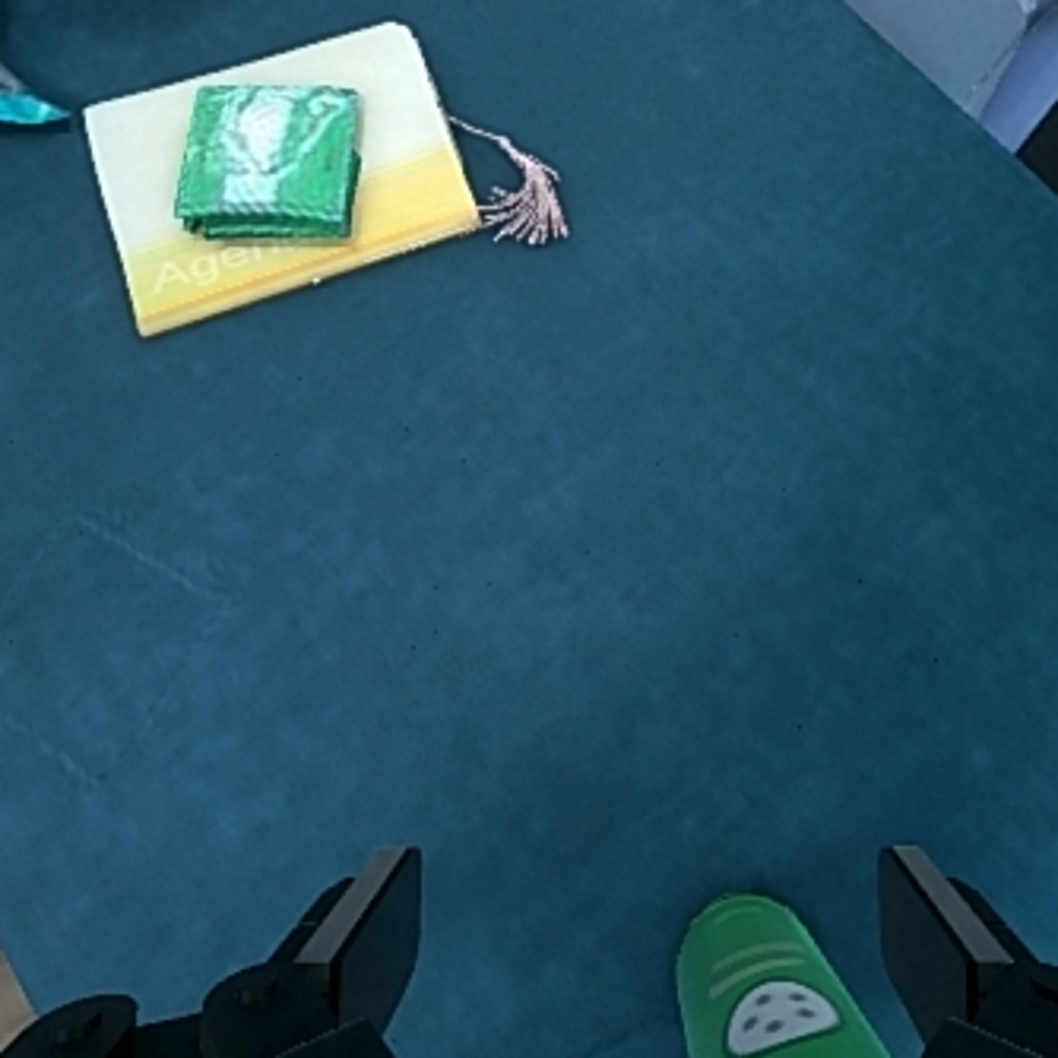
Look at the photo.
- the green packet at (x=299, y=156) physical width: 98 mm.
